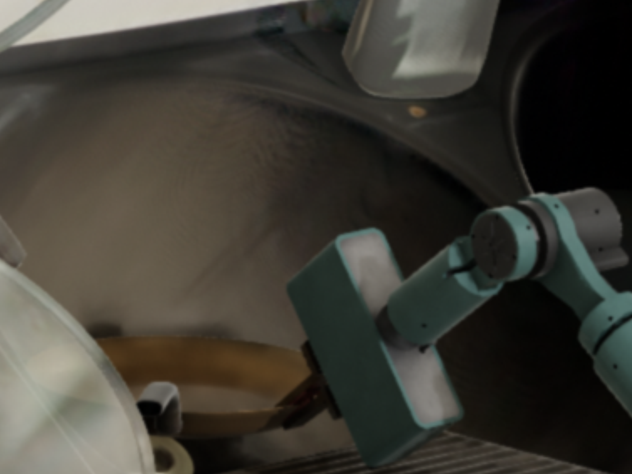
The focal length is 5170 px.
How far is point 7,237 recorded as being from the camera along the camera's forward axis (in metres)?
3.636

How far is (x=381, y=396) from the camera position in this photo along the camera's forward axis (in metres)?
3.678

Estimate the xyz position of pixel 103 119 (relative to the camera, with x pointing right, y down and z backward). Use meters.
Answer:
(-0.160, -0.088, -3.878)

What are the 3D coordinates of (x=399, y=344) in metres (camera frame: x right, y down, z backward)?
(0.059, 0.076, -3.669)

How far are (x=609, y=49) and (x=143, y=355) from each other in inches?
19.92

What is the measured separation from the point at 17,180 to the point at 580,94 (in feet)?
1.865

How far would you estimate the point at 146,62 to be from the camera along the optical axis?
3891mm

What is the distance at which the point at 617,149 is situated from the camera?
13.984 ft

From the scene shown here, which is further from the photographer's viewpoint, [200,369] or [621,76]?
[621,76]

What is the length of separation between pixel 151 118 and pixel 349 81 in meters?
0.164

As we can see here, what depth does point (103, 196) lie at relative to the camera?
12.896 feet

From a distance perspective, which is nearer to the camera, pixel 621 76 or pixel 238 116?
pixel 238 116

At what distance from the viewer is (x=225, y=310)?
400.3 centimetres

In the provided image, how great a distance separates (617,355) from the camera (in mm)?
3523

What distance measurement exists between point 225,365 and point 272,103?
205mm

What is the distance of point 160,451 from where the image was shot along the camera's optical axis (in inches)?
153.42

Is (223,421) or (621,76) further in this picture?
(621,76)
